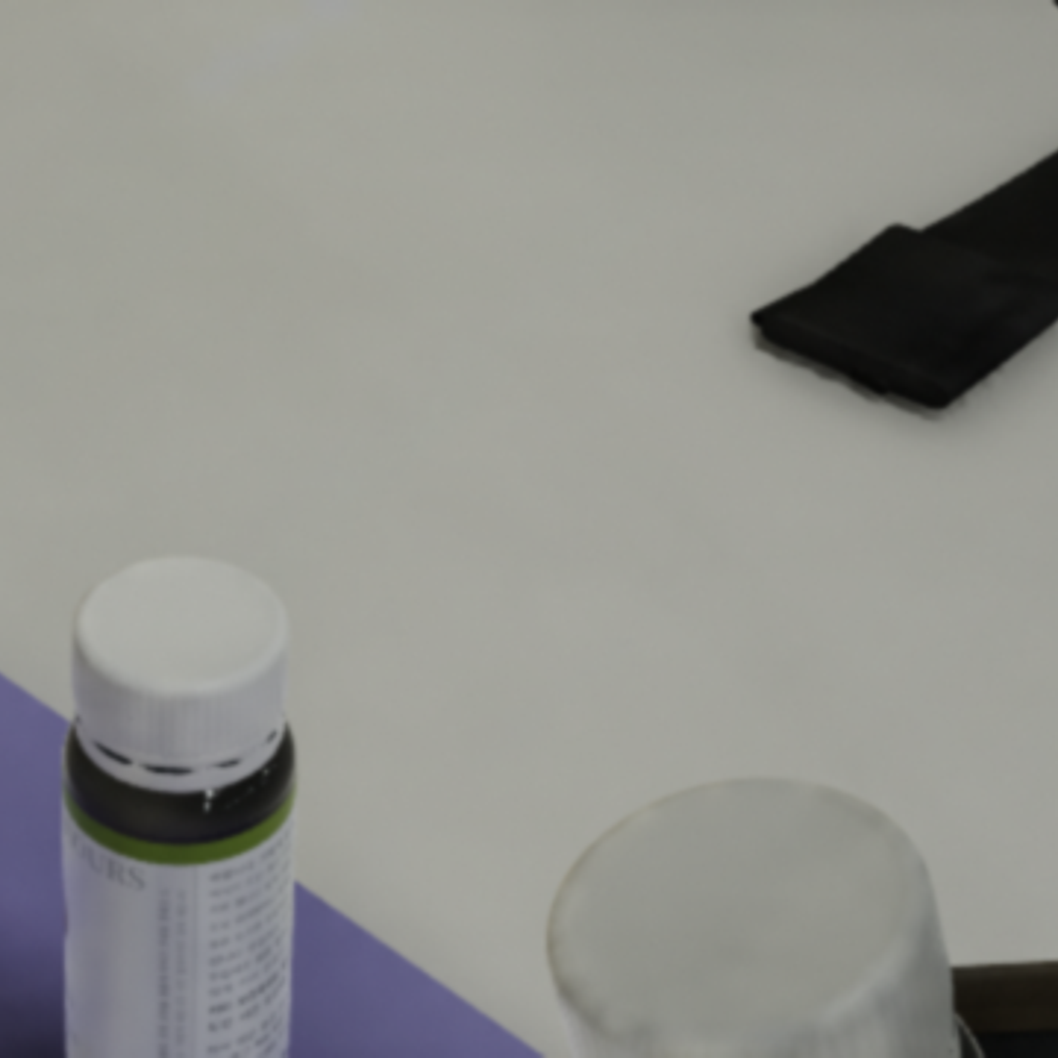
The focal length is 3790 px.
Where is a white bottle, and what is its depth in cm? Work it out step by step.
Position in the image: (224, 889)
Opposite edges: (64, 886), (293, 886)
Apparent span = 293 - 64 = 229 px
Real span ≈ 2.3 cm
Depth = focal length × real span / apparent span = 3790 × 2.3 / 229 = 38.1 cm
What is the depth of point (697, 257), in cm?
56.5
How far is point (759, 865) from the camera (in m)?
0.208
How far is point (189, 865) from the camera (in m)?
0.374
